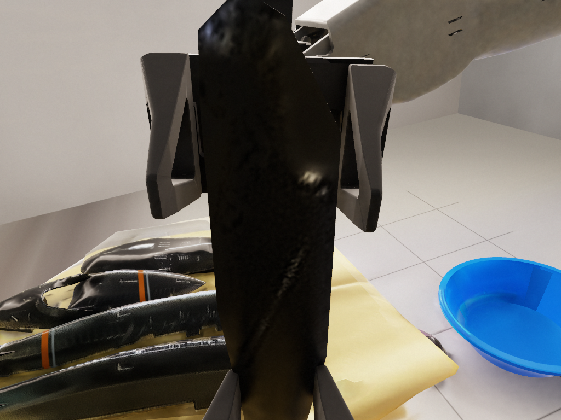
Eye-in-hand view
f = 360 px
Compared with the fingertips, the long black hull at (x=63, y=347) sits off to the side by twenty-three centimetres to the left.
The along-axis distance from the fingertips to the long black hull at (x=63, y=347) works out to nineteen centimetres.
